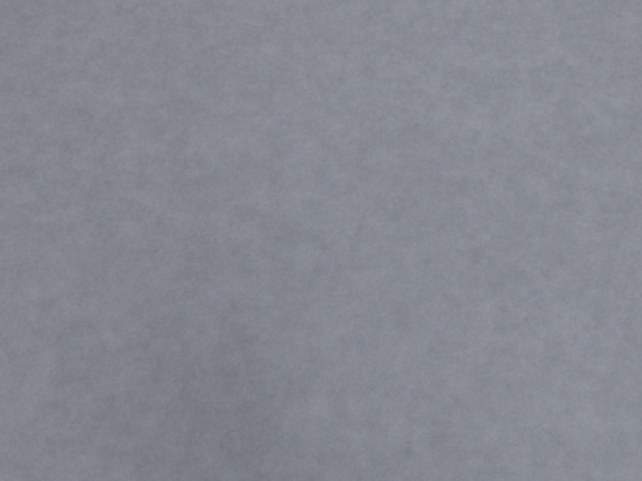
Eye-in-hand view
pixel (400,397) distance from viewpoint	130 mm
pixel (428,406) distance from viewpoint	129 mm
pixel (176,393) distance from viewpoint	130 mm
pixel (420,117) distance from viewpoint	152 mm
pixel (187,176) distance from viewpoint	146 mm
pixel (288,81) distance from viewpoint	156 mm
